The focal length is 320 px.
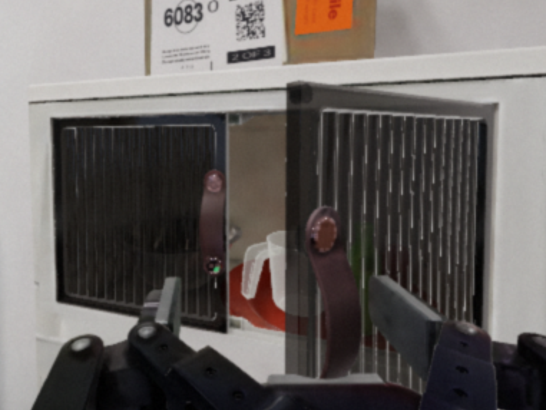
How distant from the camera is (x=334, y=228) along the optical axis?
0.148m

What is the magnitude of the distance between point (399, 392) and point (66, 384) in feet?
0.268

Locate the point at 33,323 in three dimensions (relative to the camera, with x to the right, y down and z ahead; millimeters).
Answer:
(-602, 288, 747)

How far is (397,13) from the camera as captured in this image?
535mm

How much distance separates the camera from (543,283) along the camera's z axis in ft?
0.907

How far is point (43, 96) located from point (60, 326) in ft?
0.826

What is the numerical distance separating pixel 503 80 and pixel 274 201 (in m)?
0.375

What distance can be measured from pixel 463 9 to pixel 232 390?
644 mm

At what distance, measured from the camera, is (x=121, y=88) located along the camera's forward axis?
27.4cm

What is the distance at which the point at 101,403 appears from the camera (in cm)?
9.3

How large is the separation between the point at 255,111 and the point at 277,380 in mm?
224

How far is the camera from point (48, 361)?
0.350m

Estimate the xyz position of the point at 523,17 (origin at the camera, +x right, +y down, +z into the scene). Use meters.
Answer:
(0.361, -0.289, 0.526)

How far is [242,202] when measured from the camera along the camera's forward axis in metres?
0.584

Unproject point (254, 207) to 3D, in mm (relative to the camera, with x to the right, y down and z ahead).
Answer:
(-44, -4, 584)

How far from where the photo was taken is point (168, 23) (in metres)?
0.325

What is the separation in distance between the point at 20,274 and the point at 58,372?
87.6cm

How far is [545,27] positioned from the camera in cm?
52.7
